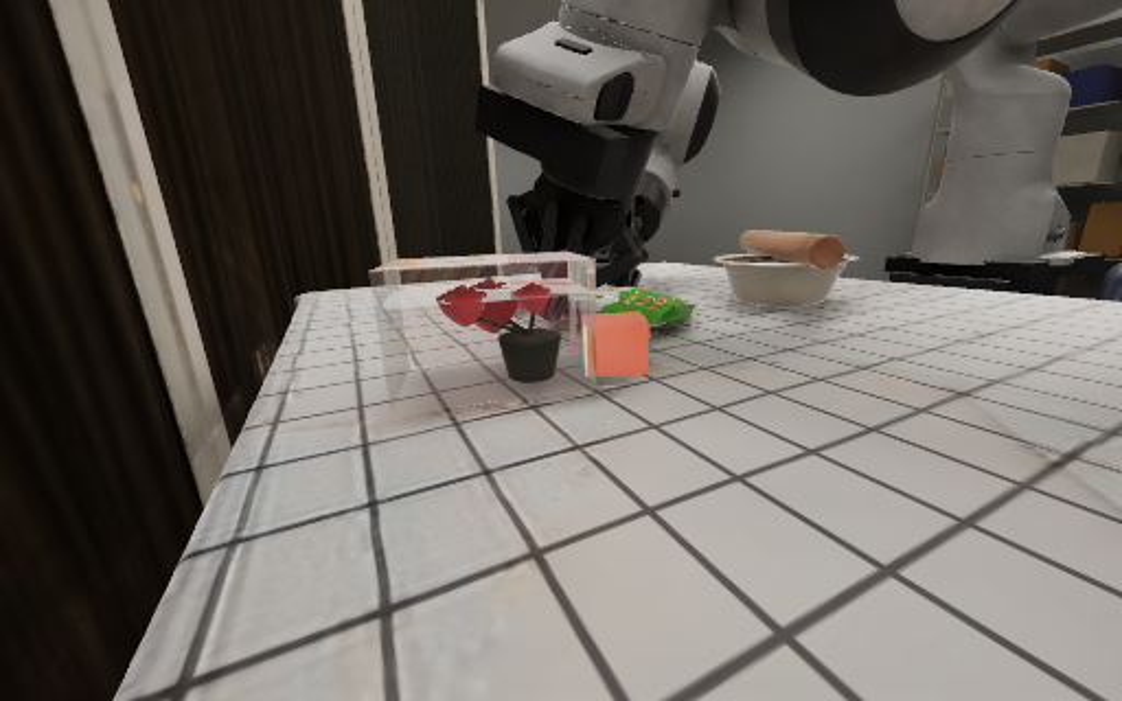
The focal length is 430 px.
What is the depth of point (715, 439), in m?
0.18
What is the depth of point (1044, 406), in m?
0.20
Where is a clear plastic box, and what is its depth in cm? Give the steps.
Pixel: (511, 347)
Edge pixels: (379, 338), (596, 313)
Size in pixels = sqrt((596 - 379)**2 + (338 - 313)**2) = 218 px
Physical size ~ 10.6 cm
Depth = focal length * physical size / size in pixels = 430 * 10.6 / 218 = 20.9 cm
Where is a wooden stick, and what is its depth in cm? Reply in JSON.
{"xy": [809, 248], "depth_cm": 34.1}
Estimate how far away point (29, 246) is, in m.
0.46
